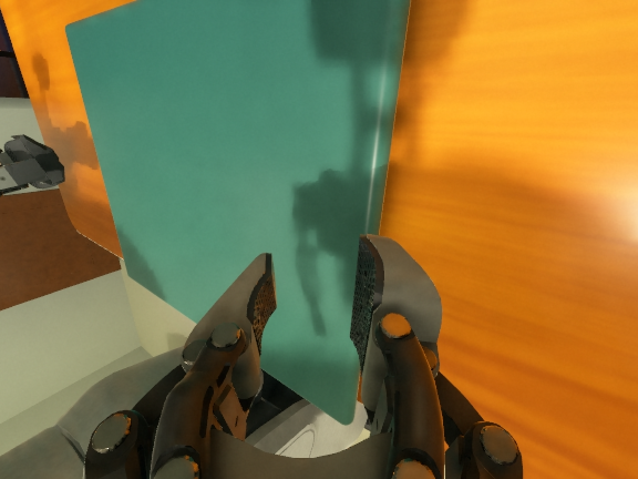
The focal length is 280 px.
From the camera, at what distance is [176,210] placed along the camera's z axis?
29.3 cm

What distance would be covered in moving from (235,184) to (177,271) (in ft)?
0.545

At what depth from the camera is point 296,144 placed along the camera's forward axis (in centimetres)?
18.1

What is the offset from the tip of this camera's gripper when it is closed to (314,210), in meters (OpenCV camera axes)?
(-0.002, -0.028, 0.058)

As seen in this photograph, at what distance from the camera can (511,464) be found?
2.47 inches

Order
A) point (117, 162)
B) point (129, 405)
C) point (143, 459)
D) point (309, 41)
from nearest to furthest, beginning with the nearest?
point (143, 459)
point (309, 41)
point (129, 405)
point (117, 162)

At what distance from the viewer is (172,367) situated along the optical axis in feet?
1.195

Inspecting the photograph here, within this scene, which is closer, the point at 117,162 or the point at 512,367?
the point at 512,367

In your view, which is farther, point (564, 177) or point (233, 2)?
point (233, 2)

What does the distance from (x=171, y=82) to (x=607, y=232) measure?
0.298 meters

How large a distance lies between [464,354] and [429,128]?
0.135 metres

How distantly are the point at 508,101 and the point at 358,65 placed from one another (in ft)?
0.236

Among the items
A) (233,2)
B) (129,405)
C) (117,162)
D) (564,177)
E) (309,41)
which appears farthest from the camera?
(117,162)

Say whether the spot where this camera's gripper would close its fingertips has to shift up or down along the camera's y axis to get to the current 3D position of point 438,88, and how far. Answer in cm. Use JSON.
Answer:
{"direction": "up", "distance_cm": 8.4}

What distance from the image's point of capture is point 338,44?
14.6cm

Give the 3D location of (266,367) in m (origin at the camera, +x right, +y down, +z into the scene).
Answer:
(-0.052, 0.127, 0.284)

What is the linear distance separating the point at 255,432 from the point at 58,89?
0.553 m

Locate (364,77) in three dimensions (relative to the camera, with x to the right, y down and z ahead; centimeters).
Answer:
(2.3, -8.2, 14.3)

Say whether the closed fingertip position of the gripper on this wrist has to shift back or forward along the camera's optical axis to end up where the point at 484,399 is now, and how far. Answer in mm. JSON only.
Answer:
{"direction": "forward", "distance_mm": 45}

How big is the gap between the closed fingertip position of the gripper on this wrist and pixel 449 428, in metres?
0.078

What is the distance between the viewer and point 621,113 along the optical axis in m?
0.108

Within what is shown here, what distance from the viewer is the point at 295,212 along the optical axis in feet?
0.652

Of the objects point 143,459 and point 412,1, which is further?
point 412,1

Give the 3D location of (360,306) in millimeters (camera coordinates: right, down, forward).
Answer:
(16, 26, 112)

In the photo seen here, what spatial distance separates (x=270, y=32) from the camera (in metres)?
0.167

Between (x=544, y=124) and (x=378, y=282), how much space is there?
4.24 inches

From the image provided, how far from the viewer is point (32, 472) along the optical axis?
246 mm
